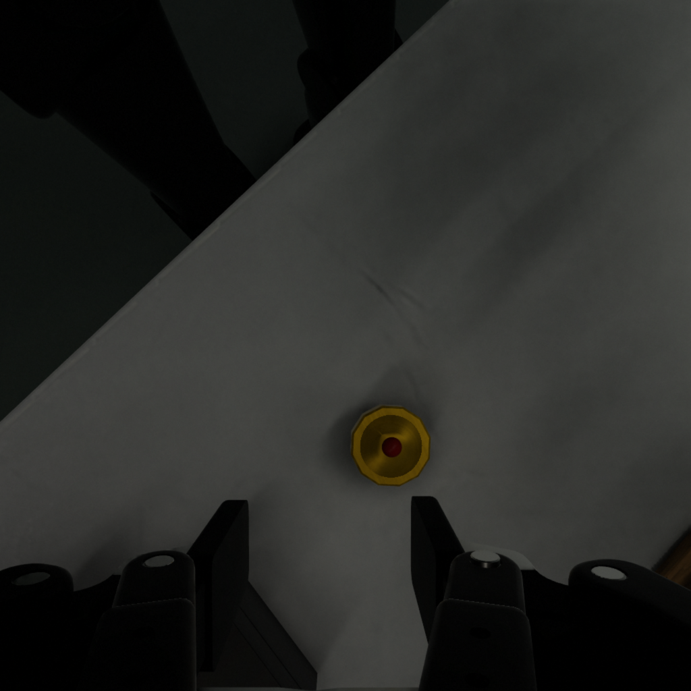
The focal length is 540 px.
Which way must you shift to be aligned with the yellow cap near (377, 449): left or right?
Right.

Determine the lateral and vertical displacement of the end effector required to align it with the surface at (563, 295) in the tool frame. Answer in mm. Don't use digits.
Right ninety-nine millimetres; up sixty-eight millimetres.

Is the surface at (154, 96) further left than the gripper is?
Yes.

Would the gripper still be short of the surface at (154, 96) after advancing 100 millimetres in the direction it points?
Yes.

